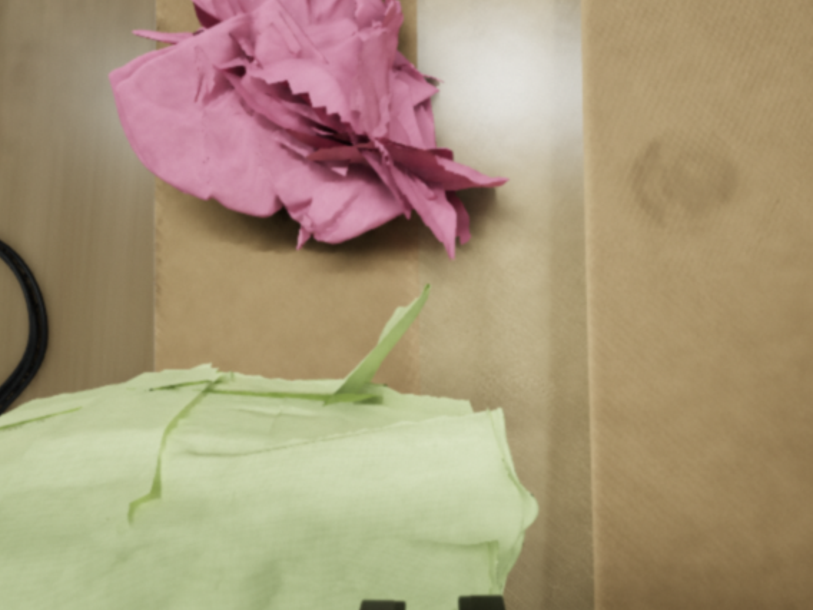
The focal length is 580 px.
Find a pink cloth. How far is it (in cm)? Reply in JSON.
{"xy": [256, 141], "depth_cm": 25.3}
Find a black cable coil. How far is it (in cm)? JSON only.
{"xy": [7, 387], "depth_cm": 57.6}
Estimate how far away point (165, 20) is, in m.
0.310
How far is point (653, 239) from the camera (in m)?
0.292
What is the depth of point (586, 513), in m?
0.288
